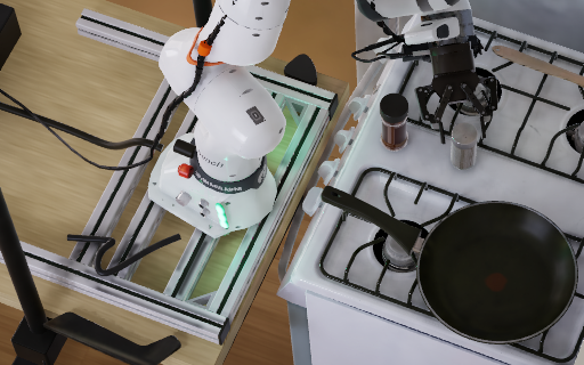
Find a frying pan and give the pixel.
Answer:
(491, 250)

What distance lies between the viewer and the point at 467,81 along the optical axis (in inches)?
142.90

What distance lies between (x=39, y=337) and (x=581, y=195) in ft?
3.167

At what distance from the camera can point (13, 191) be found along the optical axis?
375.2 cm

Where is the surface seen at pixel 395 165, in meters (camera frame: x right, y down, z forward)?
(0.180, -0.029, 3.681)

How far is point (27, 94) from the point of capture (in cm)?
384.8

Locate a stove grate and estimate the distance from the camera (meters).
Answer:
[362,289], 3.566 meters

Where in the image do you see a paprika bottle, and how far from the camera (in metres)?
(390, 132), 3.645 metres

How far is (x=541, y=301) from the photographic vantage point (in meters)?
3.505

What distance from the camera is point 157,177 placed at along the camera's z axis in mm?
3687

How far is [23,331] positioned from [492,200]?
2.759 feet

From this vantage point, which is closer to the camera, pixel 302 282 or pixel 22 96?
pixel 302 282

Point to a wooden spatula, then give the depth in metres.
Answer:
[527, 62], 3.729 metres

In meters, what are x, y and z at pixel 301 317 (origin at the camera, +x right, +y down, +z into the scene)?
(0.017, 0.239, 3.731)

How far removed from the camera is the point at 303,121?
3.746m

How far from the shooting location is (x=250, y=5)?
3182 mm

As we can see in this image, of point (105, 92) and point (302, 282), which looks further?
point (105, 92)

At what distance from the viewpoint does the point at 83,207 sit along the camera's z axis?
372.9 cm

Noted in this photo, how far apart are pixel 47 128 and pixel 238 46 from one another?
593 millimetres

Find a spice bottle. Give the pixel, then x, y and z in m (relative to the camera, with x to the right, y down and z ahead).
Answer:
(463, 156), at (0.295, -0.044, 3.627)

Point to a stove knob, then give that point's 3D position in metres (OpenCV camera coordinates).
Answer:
(330, 168), at (0.068, -0.025, 3.730)

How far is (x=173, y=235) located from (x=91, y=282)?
162mm
